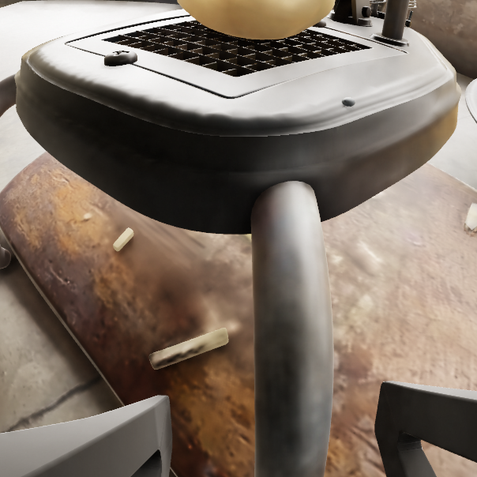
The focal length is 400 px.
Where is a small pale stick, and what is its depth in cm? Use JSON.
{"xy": [200, 347], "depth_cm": 19.8}
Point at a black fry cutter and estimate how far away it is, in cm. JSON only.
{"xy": [168, 131], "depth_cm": 9.7}
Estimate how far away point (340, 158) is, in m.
0.104
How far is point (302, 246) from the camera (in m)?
0.087
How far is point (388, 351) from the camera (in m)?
0.187
